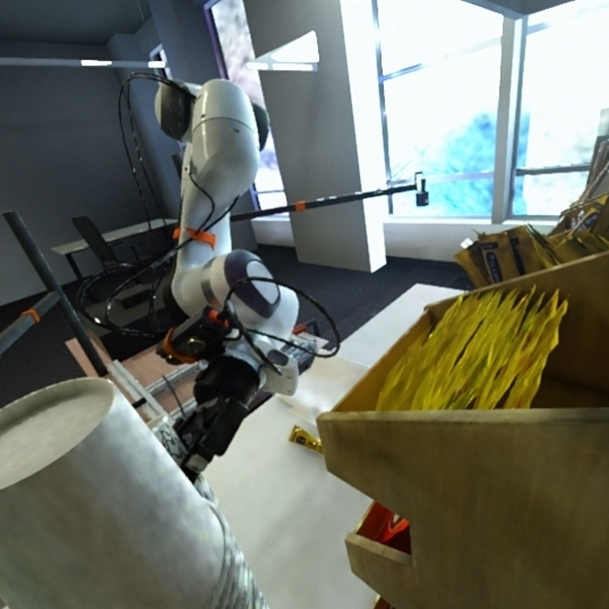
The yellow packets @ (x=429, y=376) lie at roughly 17.5 centimeters from the camera.
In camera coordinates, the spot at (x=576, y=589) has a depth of 12.3 centimeters.
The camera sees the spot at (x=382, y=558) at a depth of 22.6 centimeters.
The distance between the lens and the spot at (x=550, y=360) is 24.1 centimeters.
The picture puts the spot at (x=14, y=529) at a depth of 10.9 centimeters.
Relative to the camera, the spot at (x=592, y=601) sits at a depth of 12.0 centimeters.
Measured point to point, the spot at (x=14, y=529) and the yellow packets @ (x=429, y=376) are 17.7 centimeters apart.
